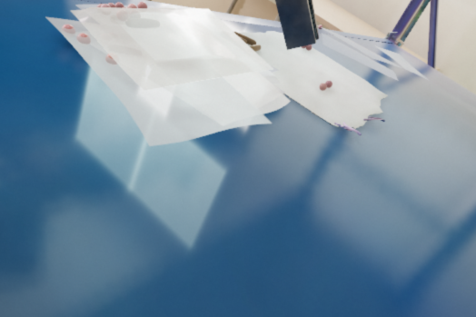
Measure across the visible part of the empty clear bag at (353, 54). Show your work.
True size ≈ 11.1 cm
Edge pixels: (322, 38), (395, 75)
Size in pixels = √((395 − 322)² + (75 − 38)²) = 82 px
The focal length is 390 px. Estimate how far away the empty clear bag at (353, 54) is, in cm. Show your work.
Distance from the camera = focal length × true size / size in pixels = 390 × 11.1 / 82 = 52.8 cm
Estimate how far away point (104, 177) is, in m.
0.14
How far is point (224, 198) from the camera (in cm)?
15.7
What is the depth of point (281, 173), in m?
0.19
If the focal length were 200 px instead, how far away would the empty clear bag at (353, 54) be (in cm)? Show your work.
Distance from the camera = focal length × true size / size in pixels = 200 × 11.1 / 82 = 27.1 cm
